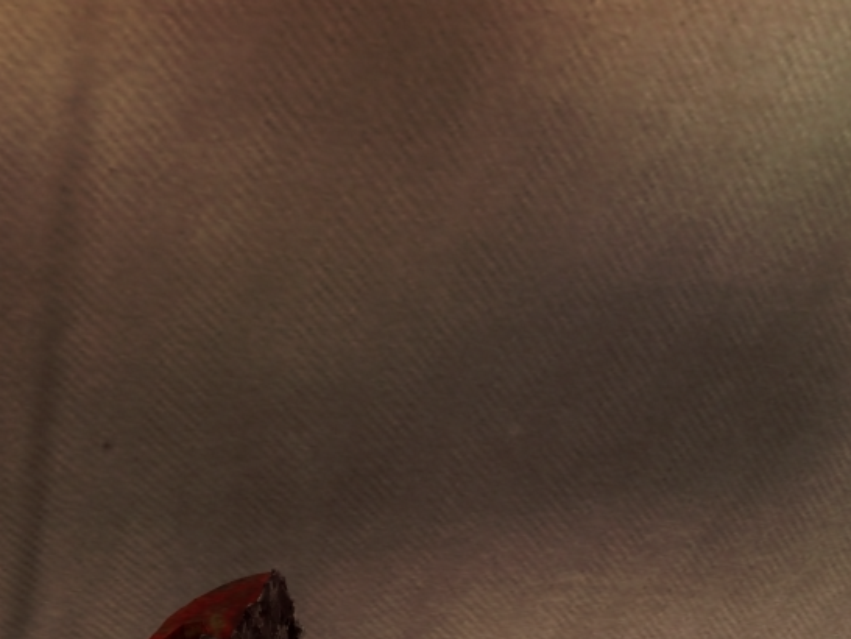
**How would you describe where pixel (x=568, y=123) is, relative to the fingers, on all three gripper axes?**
0.006 m left, 0.042 m up and 0.033 m forward

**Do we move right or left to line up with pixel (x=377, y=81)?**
Left

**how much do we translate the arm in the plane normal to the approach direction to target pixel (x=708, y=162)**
0.010 m right and 0.037 m up

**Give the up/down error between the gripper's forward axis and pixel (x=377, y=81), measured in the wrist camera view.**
0.047 m up

